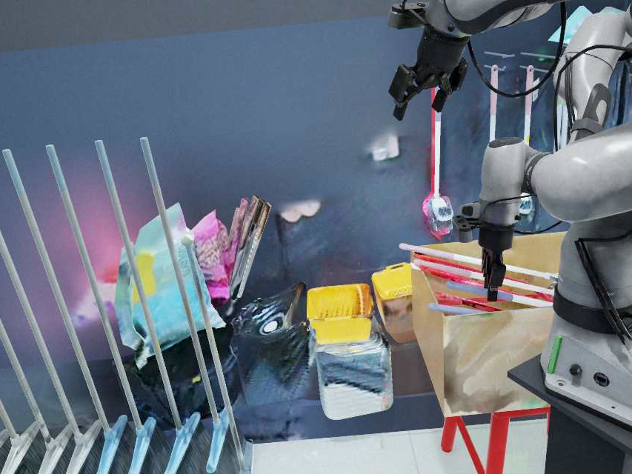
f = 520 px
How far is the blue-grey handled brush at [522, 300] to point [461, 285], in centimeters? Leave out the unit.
14

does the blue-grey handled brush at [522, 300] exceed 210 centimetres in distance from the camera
no

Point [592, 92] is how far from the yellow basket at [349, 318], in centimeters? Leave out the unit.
92

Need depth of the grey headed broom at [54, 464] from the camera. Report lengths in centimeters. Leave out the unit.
156

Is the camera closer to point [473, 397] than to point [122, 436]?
yes

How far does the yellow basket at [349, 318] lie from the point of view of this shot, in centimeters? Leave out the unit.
162

